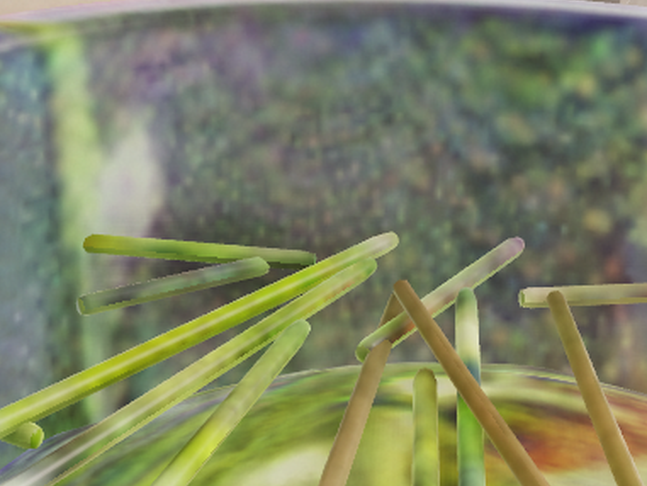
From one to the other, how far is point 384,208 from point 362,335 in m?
0.029

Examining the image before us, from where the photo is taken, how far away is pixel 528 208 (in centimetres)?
33.4

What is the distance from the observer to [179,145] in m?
0.315

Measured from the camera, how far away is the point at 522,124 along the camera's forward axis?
329mm

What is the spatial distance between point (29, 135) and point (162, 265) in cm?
4.3

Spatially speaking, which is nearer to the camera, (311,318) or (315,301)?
(315,301)

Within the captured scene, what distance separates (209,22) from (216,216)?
0.131 feet

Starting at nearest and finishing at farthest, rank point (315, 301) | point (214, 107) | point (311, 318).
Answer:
point (315, 301) → point (214, 107) → point (311, 318)

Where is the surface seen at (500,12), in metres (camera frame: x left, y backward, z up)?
(-0.037, -0.325, 0.048)

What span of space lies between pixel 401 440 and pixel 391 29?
108 mm

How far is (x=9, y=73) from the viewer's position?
0.288m

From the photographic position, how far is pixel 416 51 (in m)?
0.327

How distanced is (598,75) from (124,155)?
9.9 cm

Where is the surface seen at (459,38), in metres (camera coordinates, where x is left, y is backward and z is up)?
(-0.028, -0.326, 0.043)

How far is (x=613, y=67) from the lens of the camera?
0.323 meters

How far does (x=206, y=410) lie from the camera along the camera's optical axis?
28.0cm

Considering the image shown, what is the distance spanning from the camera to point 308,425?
25.5 cm

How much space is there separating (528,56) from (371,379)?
0.101 meters

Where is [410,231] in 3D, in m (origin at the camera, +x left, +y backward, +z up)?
(-0.019, -0.336, 0.002)

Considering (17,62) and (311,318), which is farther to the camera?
(311,318)

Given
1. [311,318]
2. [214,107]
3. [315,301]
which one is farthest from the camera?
[311,318]

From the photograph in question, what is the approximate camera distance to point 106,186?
308 millimetres
